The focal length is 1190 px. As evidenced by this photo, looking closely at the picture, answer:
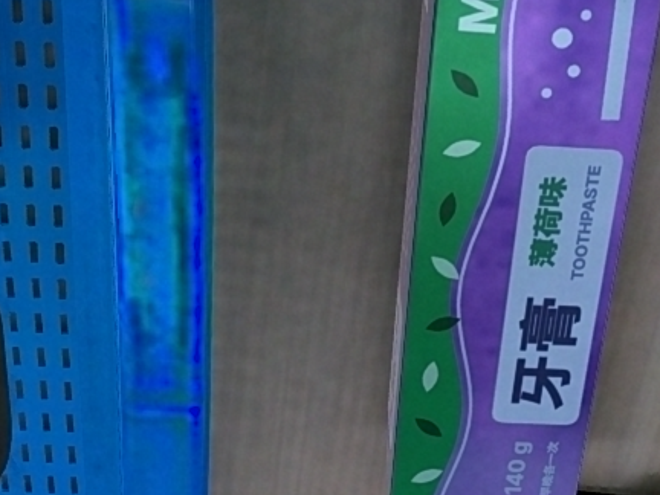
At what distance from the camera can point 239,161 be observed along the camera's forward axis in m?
0.347

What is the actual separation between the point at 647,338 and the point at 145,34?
0.693 feet

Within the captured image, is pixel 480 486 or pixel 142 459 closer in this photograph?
pixel 142 459

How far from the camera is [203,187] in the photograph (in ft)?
0.773

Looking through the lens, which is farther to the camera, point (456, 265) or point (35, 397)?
point (35, 397)

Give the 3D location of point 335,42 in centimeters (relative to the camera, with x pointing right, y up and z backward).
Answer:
(0.2, 5.7, -33.1)

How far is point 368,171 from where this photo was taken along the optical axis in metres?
0.348

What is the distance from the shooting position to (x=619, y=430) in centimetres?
38.6

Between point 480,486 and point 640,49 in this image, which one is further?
point 480,486

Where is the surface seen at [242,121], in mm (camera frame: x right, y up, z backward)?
(-25, 36, -342)

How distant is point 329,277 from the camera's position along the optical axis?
363 mm

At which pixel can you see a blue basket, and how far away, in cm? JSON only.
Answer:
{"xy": [118, 83], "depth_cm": 22.7}

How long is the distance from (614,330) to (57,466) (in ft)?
0.604

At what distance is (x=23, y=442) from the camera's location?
38.7 centimetres

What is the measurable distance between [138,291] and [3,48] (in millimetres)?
116

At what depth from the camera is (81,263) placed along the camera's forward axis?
1.173 ft

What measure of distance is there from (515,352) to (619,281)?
5.6 centimetres

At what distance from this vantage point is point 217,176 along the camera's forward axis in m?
0.349
